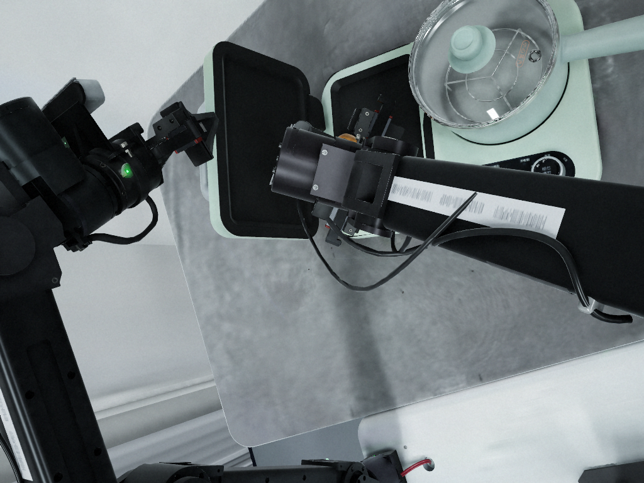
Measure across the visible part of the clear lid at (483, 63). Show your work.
Actual size ≈ 15.3 cm
Endpoints: (408, 63), (552, 63)
Size in pixels = 552 - 408 = 144 px
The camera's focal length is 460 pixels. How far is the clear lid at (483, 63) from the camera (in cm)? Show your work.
Distance from the camera = focal length * actual size / size in pixels = 460 * 15.3 / 144 = 48.9 cm
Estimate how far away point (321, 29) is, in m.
0.793
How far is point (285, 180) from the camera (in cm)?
39.0
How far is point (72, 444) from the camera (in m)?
0.325
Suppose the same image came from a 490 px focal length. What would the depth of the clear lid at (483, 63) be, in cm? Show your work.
Distance from the camera = focal length * actual size / size in pixels = 490 * 15.3 / 144 = 52.1 cm
